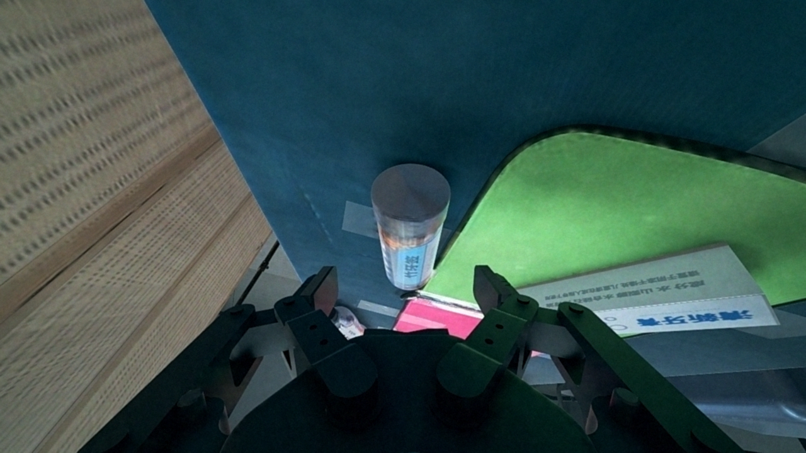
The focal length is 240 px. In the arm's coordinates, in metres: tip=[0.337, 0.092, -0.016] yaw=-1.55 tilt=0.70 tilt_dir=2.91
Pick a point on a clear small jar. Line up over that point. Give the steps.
Clear small jar: at (418, 255)
Where the gripper would land: (411, 245)
Error right in the picture: about 0.006 m
Error up in the picture: about -0.016 m
Picture right, in the arm's axes = (cos(yaw), sin(yaw)) = (cos(-1.55), sin(-1.55)) = (0.021, -1.000)
Picture up, in the arm's axes = (-sin(yaw), cos(yaw)) = (1.000, 0.021)
Move = error right * picture right + error up * picture up = 0.006 * (0.021, -1.000) + (-0.016) * (1.000, 0.021) = (-0.016, -0.006) m
Target = tip + move = (0.337, 0.092) + (-0.016, -0.006) = (0.321, 0.086) m
Length of the move = sqrt((-0.016)^2 + (-0.006)^2) = 0.017 m
Lined up to begin with (within 0.02 m)? 0.017 < 0.02, so yes
